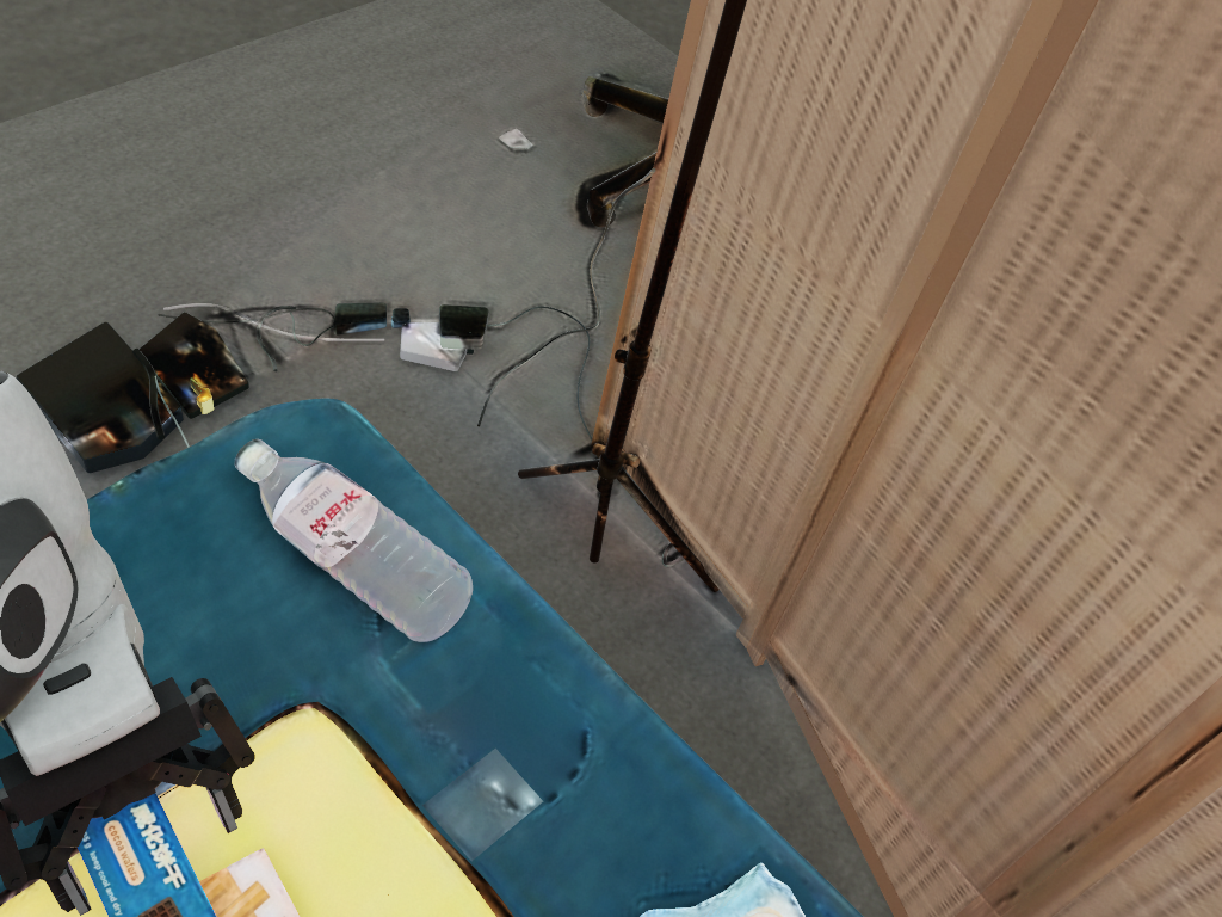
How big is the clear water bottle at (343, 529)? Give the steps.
Real span ~ 22.0 cm
Endpoints: (257, 461), (458, 619)
Apparent span = sqrt((458 - 257)**2 + (619 - 461)**2) = 256 px
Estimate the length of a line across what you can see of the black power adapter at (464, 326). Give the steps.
Real span ~ 8.6 cm
Endpoints: (439, 326), (486, 327)
Apparent span = sqrt((486 - 439)**2 + (327 - 326)**2) = 47 px
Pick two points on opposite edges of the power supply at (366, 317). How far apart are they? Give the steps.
Real span ~ 9.4 cm
Endpoints: (334, 319), (386, 317)
Apparent span = sqrt((386 - 334)**2 + (319 - 317)**2) = 52 px
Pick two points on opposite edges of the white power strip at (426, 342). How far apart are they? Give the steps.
Real span ~ 13.5 cm
Endpoints: (401, 337), (473, 353)
Apparent span = sqrt((473 - 401)**2 + (353 - 337)**2) = 74 px
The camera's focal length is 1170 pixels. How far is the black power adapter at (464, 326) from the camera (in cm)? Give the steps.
Distance = focal length * real span / apparent span = 1170 * 8.6 / 47 = 214.1 cm
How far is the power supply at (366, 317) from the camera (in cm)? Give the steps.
Distance = focal length * real span / apparent span = 1170 * 9.4 / 52 = 211.5 cm
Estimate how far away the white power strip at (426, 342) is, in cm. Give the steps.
Distance = focal length * real span / apparent span = 1170 * 13.5 / 74 = 213.4 cm
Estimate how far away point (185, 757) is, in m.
0.702
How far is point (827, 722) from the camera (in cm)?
166.0
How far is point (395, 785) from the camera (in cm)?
87.1
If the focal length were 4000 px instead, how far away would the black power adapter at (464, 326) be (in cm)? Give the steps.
Distance = focal length * real span / apparent span = 4000 * 8.6 / 47 = 731.9 cm
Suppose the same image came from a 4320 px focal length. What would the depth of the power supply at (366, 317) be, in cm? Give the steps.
Distance = focal length * real span / apparent span = 4320 * 9.4 / 52 = 780.9 cm
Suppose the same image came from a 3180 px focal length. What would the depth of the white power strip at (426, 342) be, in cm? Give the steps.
Distance = focal length * real span / apparent span = 3180 * 13.5 / 74 = 580.1 cm
